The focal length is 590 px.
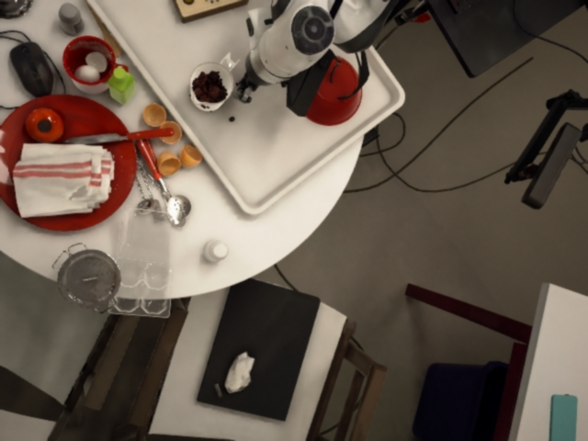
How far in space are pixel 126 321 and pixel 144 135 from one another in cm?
40.1

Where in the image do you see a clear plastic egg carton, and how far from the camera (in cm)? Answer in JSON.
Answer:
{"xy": [140, 232], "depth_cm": 113.5}

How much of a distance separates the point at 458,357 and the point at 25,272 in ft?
4.83

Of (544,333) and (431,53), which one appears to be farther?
(431,53)

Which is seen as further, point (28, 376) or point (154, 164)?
point (28, 376)

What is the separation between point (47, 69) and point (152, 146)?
9.20 inches

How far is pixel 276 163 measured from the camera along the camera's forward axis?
1.23 metres

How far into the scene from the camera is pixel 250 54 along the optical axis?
3.370 ft

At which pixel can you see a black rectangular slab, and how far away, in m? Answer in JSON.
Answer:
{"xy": [275, 369], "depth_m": 1.528}

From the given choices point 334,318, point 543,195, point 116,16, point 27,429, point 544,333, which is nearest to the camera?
point 543,195

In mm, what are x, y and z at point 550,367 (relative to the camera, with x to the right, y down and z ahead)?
(597, 343, 1365)

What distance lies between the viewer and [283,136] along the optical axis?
1236mm

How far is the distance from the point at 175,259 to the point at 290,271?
84.9 centimetres

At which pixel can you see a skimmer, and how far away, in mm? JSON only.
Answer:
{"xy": [170, 203], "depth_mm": 1160}

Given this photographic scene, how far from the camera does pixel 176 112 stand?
3.790ft

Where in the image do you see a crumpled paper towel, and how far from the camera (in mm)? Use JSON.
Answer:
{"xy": [241, 367], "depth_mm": 1477}

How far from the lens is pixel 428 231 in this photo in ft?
6.96

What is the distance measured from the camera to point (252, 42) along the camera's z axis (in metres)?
1.01

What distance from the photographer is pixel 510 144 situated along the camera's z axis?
7.362 feet

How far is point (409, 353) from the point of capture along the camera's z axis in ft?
6.78

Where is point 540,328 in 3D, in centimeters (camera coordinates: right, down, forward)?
(57.4, 25.1, 136.7)

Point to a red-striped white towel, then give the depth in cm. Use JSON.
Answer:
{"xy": [64, 178], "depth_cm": 104.0}
